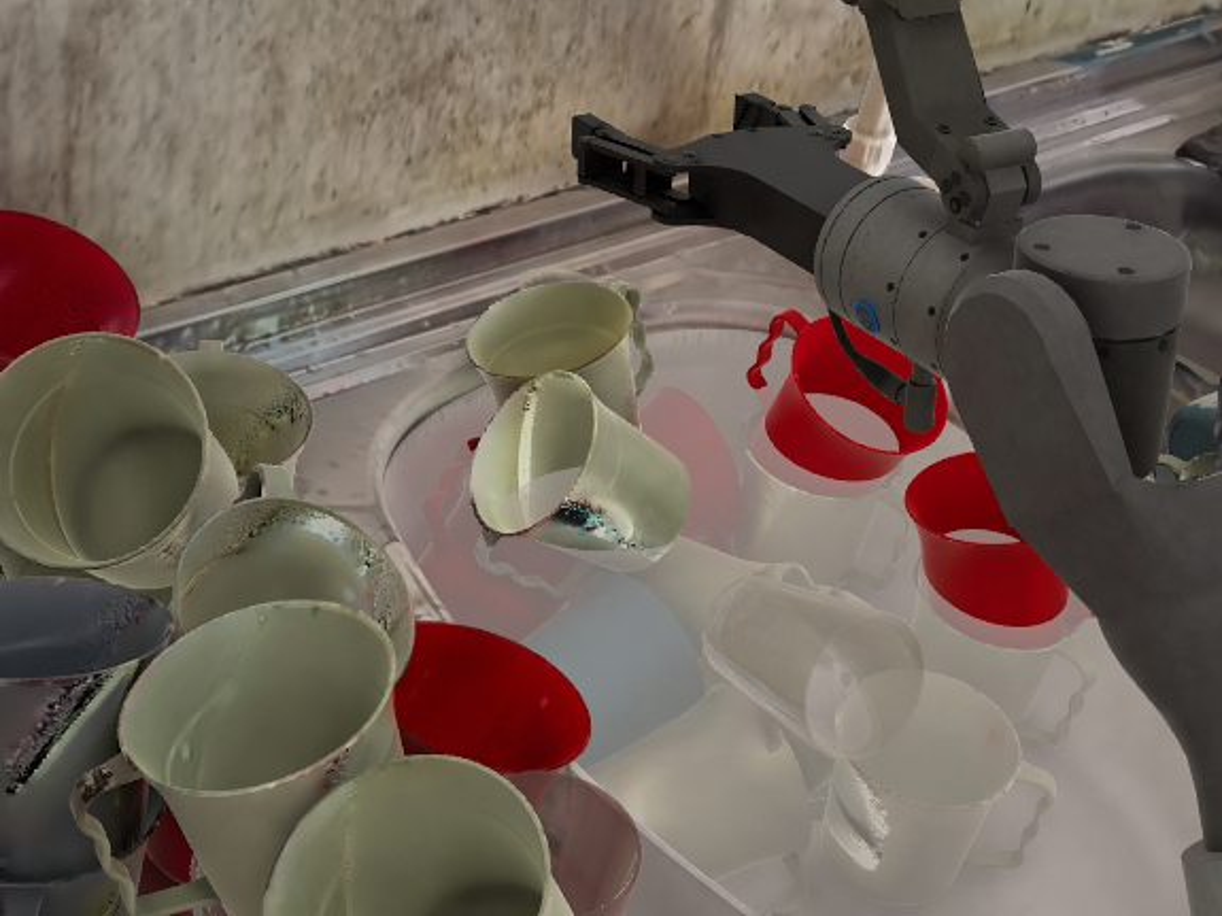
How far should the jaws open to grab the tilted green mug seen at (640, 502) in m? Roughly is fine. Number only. 0.10
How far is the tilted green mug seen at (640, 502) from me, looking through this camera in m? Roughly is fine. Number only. 1.05
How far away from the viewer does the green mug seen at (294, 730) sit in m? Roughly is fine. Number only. 0.75
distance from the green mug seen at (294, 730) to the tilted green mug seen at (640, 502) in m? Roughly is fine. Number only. 0.32
